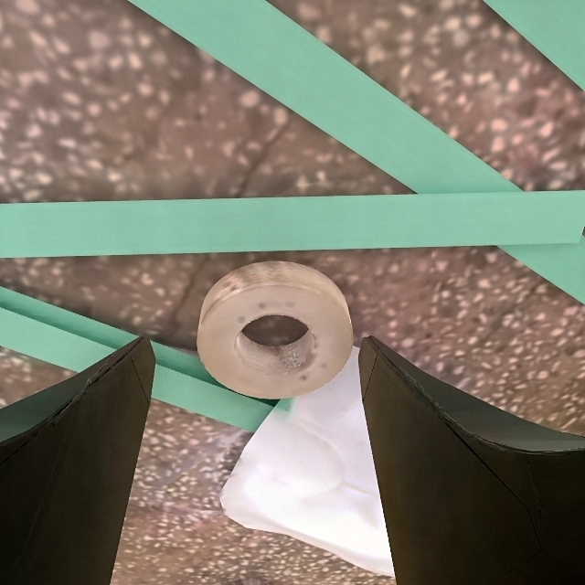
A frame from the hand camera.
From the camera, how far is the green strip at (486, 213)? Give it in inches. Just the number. 5.3
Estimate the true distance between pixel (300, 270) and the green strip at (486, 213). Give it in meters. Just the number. 0.051
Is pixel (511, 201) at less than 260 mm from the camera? Yes
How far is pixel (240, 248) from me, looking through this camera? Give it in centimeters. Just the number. 13.9
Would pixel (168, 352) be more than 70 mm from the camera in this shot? Yes
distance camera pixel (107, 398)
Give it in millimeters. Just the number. 111
